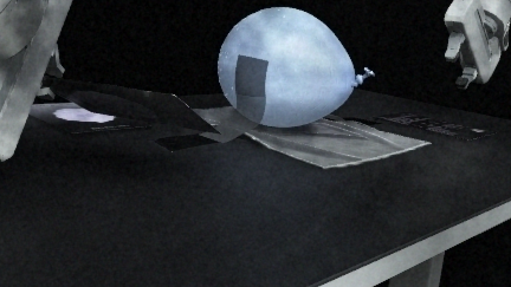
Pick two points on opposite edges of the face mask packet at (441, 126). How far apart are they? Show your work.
True span ≈ 17.4 cm
Opposite edges: (386, 114), (482, 136)
Apparent span = √((482 - 386)² + (136 - 114)²) = 98 px
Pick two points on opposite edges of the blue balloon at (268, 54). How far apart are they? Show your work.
True span ≈ 18.5 cm
Opposite edges: (237, 23), (328, 114)
Apparent span = √((328 - 237)² + (114 - 23)²) = 129 px
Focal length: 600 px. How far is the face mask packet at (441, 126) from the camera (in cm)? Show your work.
Depth = focal length × true span / apparent span = 600 × 17.4 / 98 = 106.5 cm
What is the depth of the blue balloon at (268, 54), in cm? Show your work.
Depth = focal length × true span / apparent span = 600 × 18.5 / 129 = 86.0 cm
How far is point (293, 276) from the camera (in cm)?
42.2
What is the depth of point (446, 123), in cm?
108.3
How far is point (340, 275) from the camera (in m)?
0.436
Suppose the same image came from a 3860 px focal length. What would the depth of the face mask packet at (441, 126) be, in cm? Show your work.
Depth = focal length × true span / apparent span = 3860 × 17.4 / 98 = 685.3 cm
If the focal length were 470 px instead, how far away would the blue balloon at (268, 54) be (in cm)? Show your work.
Depth = focal length × true span / apparent span = 470 × 18.5 / 129 = 67.4 cm
